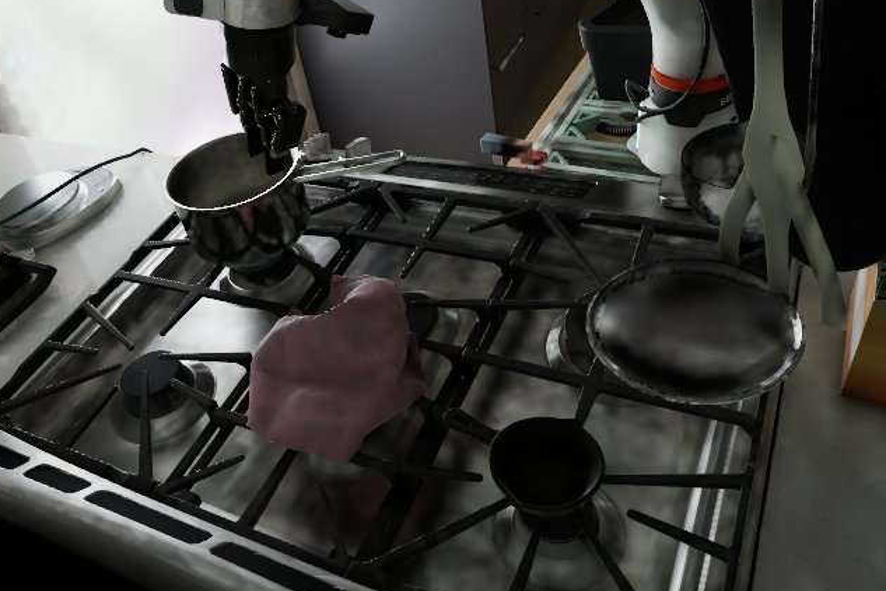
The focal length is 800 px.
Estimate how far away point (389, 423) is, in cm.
84.3
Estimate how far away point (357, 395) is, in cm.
75.5
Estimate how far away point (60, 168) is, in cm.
140.6
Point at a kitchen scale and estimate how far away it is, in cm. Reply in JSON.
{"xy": [66, 212], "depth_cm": 123.8}
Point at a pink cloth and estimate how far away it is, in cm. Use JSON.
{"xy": [300, 364], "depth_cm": 79.7}
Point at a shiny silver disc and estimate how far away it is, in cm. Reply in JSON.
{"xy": [690, 350], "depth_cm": 31.7}
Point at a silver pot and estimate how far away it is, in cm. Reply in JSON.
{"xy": [216, 205], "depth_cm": 109.4}
